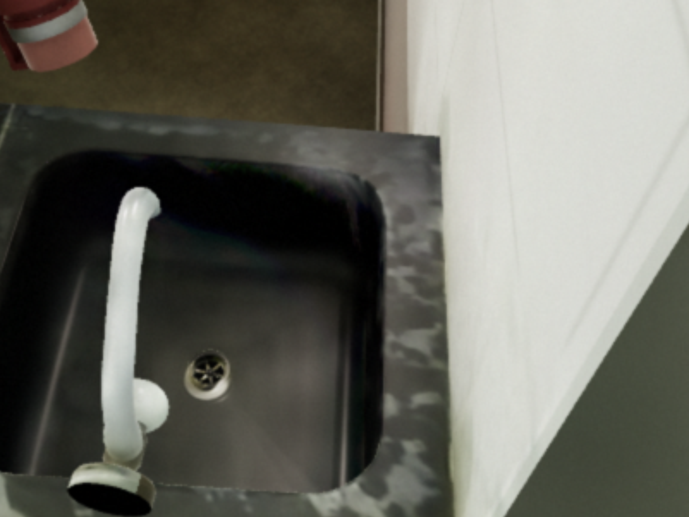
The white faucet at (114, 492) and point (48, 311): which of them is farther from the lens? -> Point (48, 311)
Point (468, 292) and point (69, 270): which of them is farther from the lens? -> Point (69, 270)
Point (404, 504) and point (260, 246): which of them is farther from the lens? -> Point (260, 246)
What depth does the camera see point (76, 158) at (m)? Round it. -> About 1.16 m
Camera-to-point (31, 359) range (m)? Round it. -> About 1.16 m
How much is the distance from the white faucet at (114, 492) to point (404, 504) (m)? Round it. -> About 0.32 m
